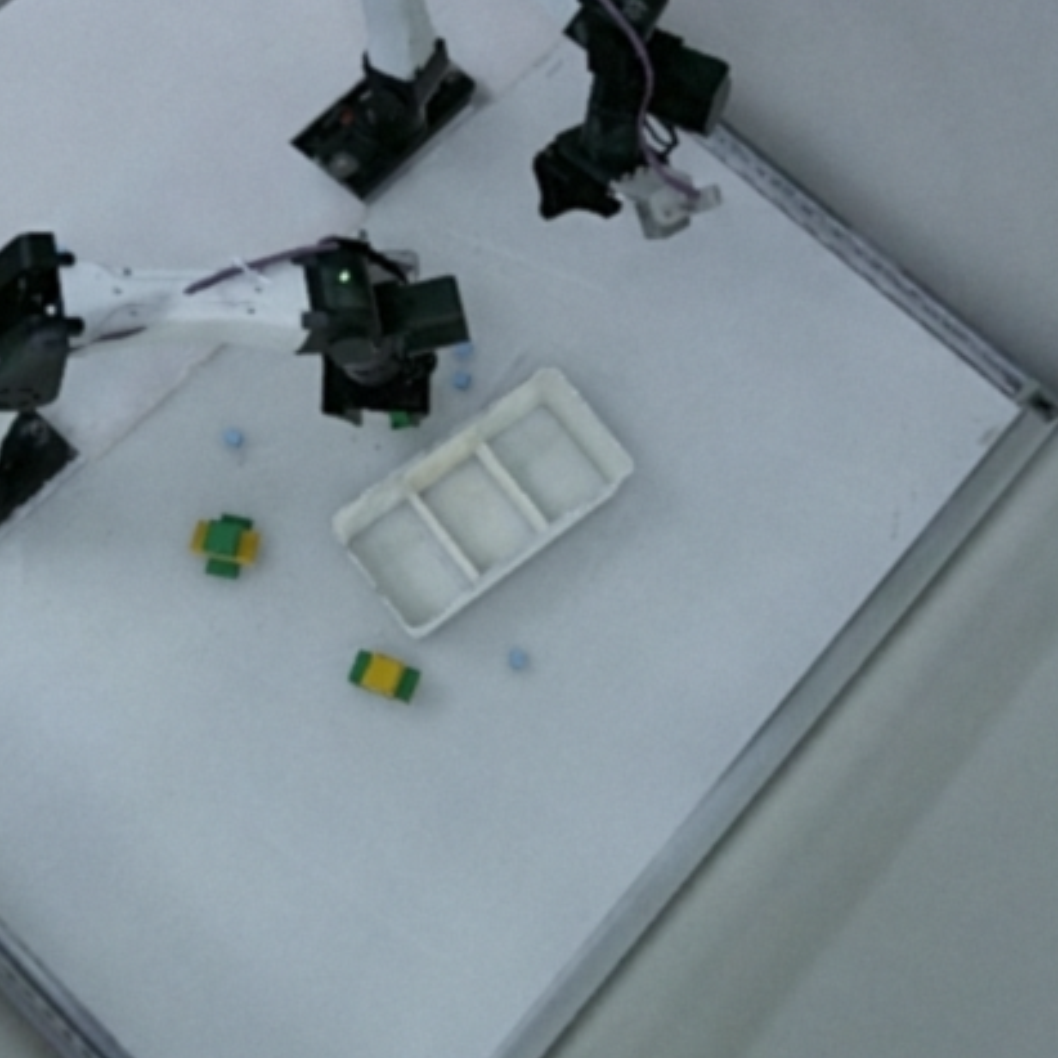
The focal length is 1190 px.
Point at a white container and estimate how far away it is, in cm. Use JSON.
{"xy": [436, 557], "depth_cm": 125.2}
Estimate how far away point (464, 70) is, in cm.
142.8
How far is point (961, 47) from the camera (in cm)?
114.3
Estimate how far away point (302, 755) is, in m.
1.186
